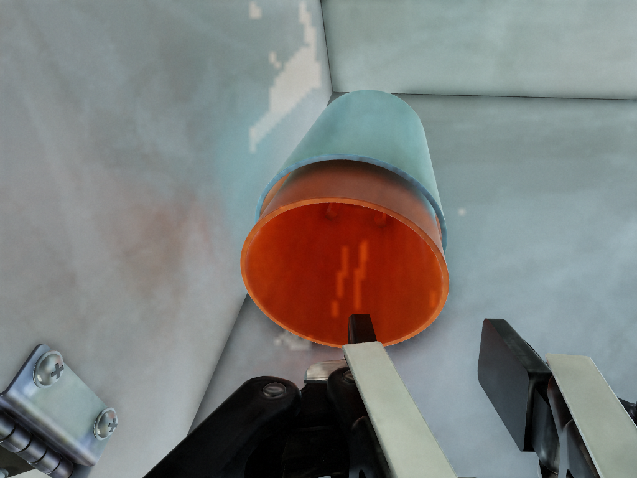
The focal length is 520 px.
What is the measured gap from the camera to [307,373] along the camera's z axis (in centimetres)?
13.3

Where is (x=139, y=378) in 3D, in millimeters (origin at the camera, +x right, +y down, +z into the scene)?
(-58, 45, 169)

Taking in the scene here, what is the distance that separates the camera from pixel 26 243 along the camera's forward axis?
0.120 meters

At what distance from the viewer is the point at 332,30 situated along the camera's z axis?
0.322 m

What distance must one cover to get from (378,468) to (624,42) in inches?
11.46

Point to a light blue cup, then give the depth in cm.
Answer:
(365, 130), 20.5 cm

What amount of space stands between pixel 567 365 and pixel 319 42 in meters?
0.256

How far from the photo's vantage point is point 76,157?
0.434ft

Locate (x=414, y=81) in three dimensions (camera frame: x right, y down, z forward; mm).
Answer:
(61, -100, 333)

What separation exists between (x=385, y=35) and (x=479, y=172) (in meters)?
0.104

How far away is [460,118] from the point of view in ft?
1.036

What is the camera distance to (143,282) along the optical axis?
0.543 ft

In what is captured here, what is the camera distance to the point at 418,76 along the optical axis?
0.330m

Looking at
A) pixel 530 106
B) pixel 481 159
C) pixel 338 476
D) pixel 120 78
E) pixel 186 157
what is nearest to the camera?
pixel 338 476

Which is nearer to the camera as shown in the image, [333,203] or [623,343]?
[623,343]

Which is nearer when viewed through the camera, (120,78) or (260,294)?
(120,78)

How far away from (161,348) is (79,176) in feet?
0.232

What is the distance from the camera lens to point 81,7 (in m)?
0.129
